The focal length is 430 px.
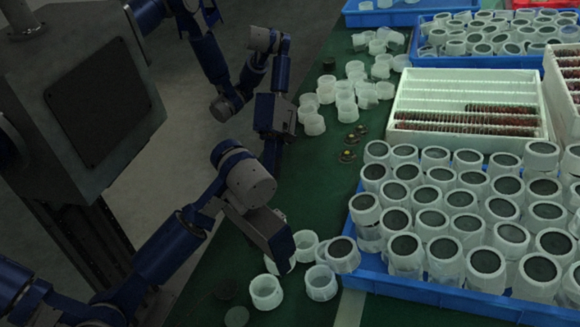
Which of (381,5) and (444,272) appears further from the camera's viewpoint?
(381,5)

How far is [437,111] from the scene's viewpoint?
4.031 feet

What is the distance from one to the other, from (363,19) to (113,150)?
4.354 ft

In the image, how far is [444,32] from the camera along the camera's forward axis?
1528 mm

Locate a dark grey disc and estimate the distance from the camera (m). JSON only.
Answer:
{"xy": [224, 286], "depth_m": 0.939}

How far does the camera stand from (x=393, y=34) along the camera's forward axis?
5.325ft

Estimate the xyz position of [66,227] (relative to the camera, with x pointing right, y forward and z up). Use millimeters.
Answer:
(-537, 1056, -153)

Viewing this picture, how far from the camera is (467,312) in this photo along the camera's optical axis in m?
0.82

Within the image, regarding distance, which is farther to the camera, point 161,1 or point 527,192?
point 161,1

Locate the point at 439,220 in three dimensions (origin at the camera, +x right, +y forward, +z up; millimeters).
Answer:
(289, 833, -110)

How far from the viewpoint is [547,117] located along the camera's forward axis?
1.16 m

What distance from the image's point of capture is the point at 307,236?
1000 mm

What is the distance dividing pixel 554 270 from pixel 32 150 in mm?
884

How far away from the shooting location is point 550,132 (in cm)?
113.3

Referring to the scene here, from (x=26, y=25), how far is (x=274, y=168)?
55.2 centimetres

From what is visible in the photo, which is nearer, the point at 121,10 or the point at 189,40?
the point at 121,10

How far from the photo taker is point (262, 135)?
0.97 metres

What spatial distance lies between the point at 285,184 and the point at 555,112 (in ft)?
2.38
